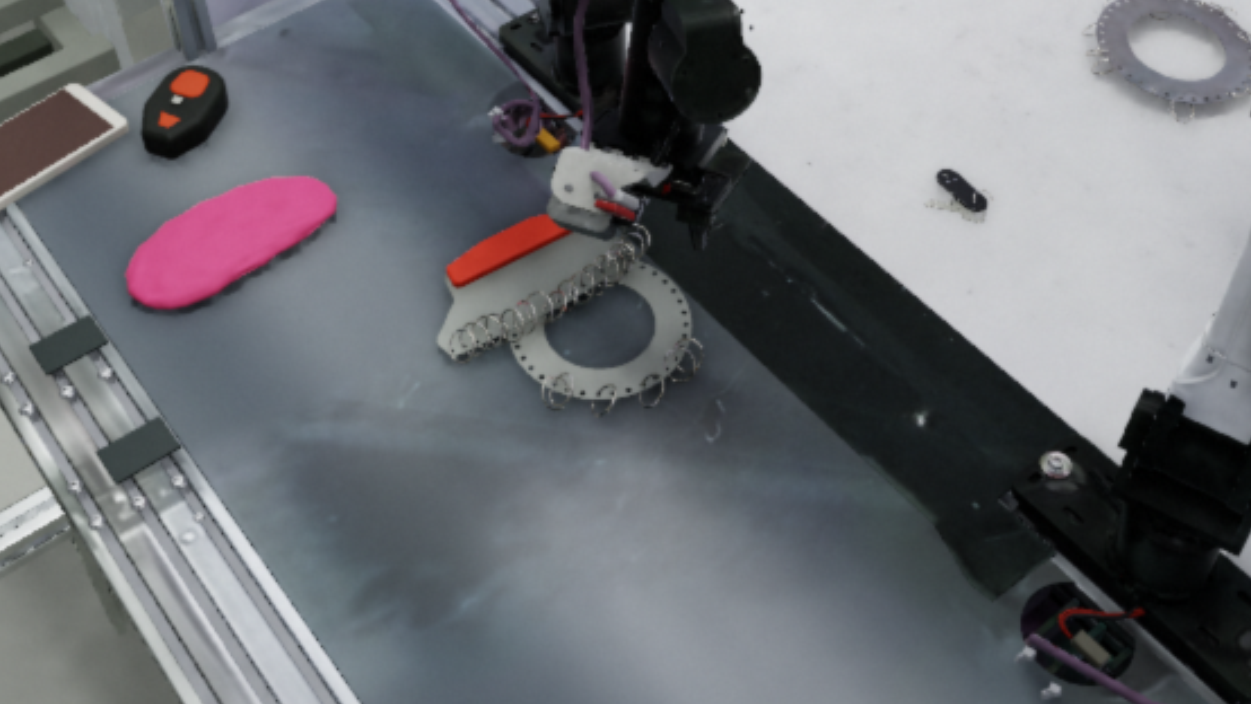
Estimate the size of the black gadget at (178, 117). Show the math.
Real span: about 9.3 cm
Edges: (152, 153), (214, 70)
Span in pixels = sqrt((214 - 152)^2 + (153 - 70)^2) = 104 px
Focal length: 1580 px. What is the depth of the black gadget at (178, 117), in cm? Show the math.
Depth = focal length * real span / span in pixels = 1580 * 9.3 / 104 = 141.3 cm
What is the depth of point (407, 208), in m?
1.297
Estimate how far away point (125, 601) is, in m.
1.053
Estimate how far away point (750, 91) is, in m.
0.949
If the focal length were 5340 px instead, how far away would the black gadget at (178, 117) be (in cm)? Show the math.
Depth = focal length * real span / span in pixels = 5340 * 9.3 / 104 = 477.5 cm
